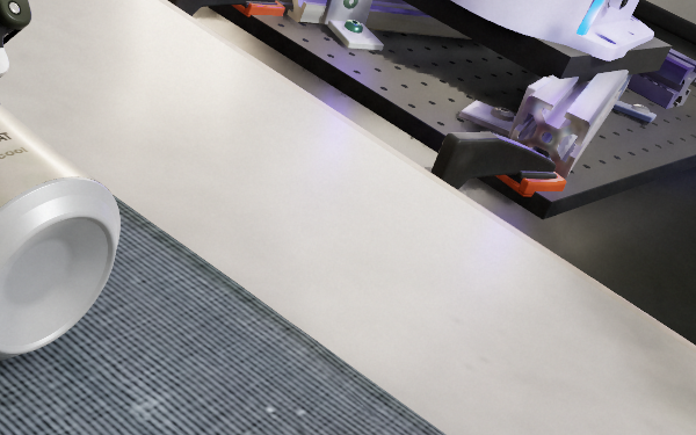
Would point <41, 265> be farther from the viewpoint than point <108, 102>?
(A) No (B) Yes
(A)
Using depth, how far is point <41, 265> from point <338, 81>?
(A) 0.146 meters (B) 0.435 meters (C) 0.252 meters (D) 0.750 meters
(B)
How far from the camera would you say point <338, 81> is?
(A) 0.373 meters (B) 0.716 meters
(B)
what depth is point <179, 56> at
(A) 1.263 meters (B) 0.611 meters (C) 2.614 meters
(B)
